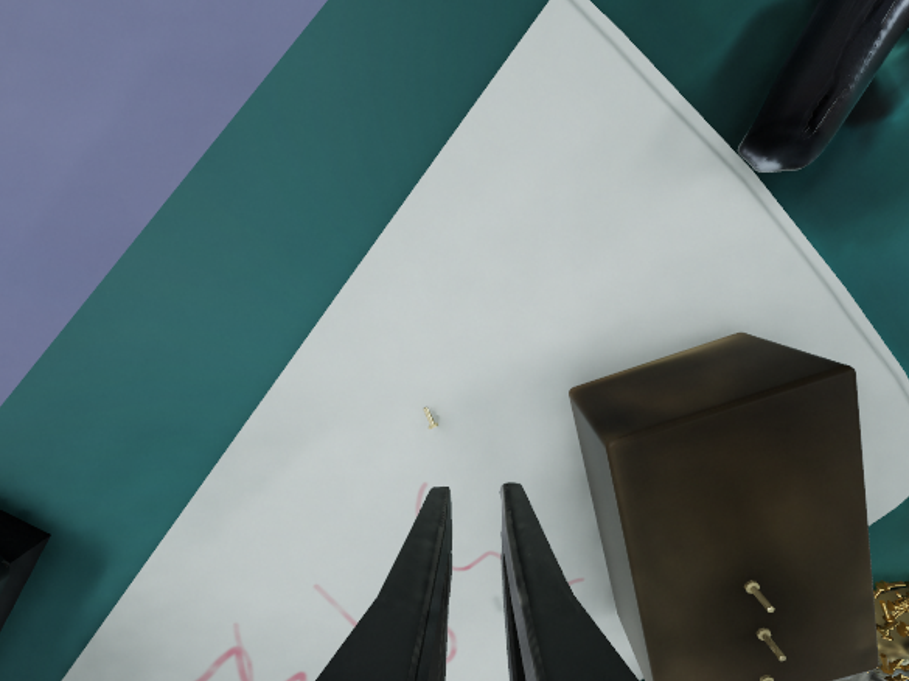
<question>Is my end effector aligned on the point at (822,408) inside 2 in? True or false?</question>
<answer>False</answer>
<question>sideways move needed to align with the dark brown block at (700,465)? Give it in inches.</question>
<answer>Right: 2.7 in</answer>
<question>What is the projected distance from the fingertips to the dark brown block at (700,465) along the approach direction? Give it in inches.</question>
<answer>Roughly 0.7 in</answer>
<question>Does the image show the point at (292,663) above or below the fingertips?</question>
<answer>Below</answer>
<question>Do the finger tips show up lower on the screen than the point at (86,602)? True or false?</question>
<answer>False</answer>
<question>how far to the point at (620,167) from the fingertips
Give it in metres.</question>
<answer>Roughly 0.121 m</answer>
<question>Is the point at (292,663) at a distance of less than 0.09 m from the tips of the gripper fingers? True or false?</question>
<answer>False</answer>
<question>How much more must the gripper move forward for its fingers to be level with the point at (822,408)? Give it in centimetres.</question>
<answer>Roughly 2.3 cm</answer>
